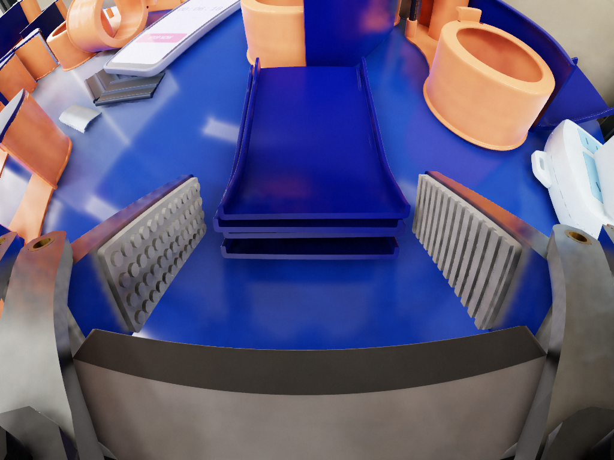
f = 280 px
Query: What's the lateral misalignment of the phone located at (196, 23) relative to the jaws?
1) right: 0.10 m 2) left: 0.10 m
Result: 2
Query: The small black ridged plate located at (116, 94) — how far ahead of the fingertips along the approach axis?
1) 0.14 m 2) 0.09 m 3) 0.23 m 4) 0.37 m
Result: 2
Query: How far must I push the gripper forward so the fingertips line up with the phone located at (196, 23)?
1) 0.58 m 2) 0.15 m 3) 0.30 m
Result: 2
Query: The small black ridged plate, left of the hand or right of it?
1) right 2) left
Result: 2
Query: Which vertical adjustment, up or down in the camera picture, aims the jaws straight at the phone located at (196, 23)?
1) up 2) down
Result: 1
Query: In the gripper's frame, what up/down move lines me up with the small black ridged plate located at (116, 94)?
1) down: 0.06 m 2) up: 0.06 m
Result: 2
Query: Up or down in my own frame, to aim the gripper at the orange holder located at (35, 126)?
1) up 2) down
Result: 1
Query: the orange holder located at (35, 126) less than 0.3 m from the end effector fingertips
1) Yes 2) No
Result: 1
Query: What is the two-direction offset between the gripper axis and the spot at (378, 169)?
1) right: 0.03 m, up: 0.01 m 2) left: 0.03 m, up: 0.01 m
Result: 1
